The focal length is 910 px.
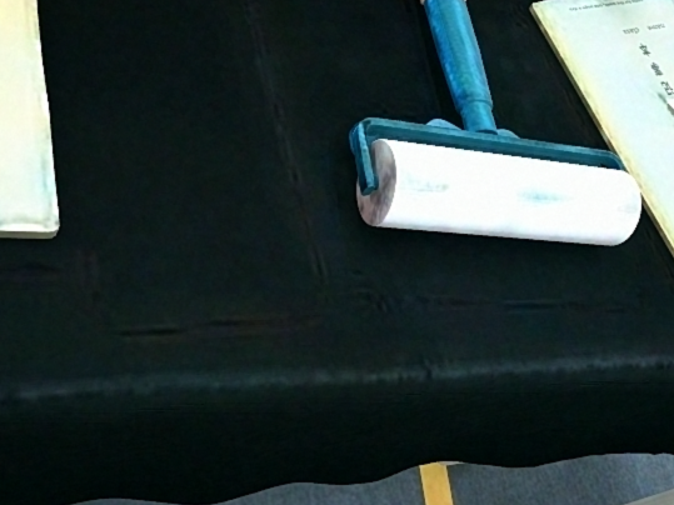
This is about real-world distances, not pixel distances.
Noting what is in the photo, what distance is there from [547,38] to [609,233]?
6.47 inches

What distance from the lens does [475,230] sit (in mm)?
475

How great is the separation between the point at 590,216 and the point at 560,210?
2.1cm

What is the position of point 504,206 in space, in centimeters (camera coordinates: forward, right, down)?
(46.8, 8.7, -2.4)

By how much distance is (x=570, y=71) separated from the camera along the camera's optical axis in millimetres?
593

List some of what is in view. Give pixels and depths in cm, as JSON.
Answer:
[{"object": "lint roller", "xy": [479, 173], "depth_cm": 46.1}]

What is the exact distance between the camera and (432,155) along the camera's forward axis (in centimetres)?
45.4

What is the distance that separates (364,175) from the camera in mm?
449

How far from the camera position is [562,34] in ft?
1.99

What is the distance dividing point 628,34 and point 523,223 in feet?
0.78

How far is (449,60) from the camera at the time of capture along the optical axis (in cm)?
52.9

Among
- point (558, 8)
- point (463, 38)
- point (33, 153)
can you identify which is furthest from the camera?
point (558, 8)

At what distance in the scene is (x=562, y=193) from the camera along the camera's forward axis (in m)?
0.48

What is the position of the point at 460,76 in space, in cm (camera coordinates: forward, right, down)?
(52.3, 7.1, -10.1)

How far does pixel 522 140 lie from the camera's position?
1.655ft

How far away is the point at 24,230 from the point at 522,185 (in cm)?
24.5

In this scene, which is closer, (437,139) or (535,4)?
(437,139)

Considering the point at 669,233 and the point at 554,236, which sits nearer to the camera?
the point at 554,236
